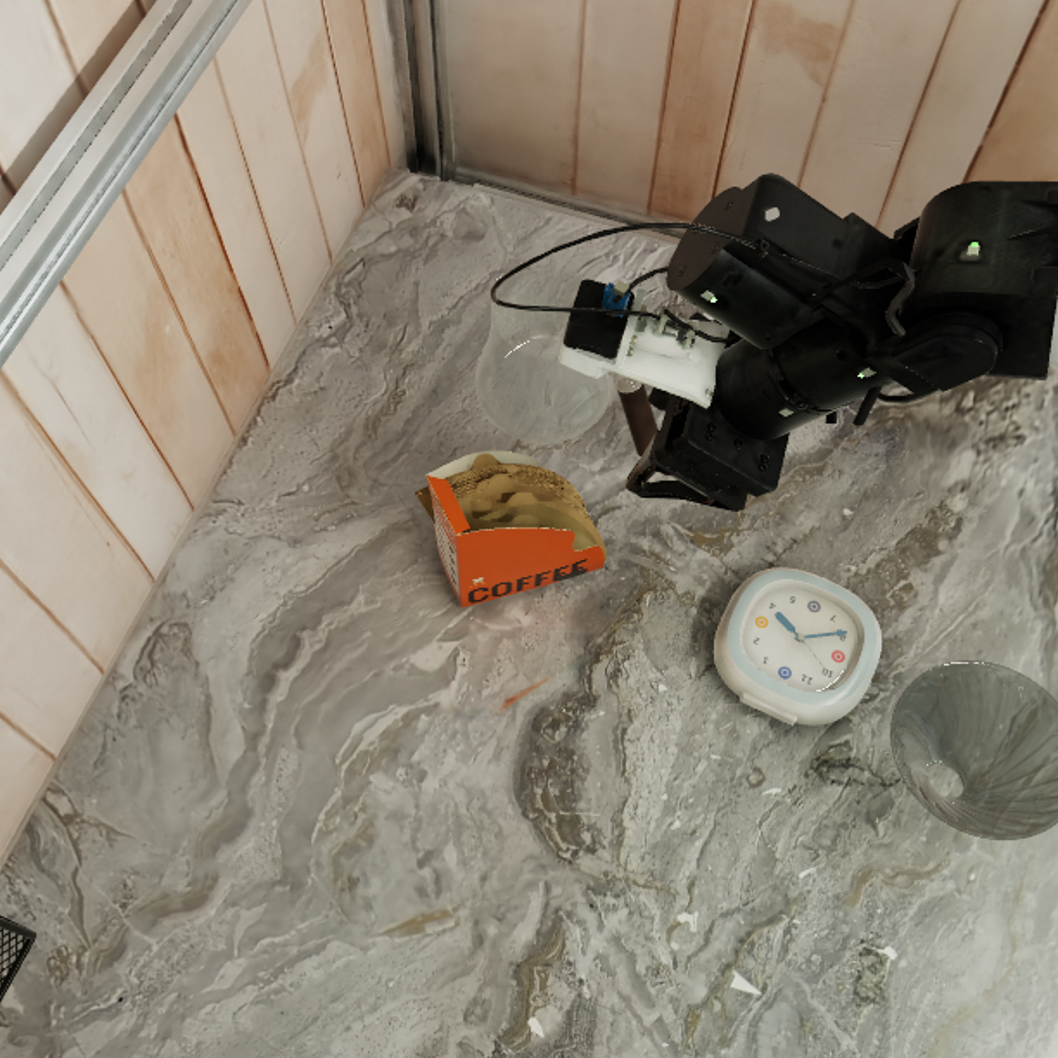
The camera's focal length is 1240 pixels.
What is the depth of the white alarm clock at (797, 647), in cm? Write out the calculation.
True size ~ 10.4 cm
Opposite edges: (724, 610), (869, 683)
Size in the image = sqrt((869 - 724)**2 + (683 - 610)**2) = 162 px
Depth = focal length * true size / size in the image = 1240 * 10.4 / 162 = 79.6 cm
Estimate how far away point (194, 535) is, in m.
0.945
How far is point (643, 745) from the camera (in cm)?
84.2
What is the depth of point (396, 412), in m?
0.982
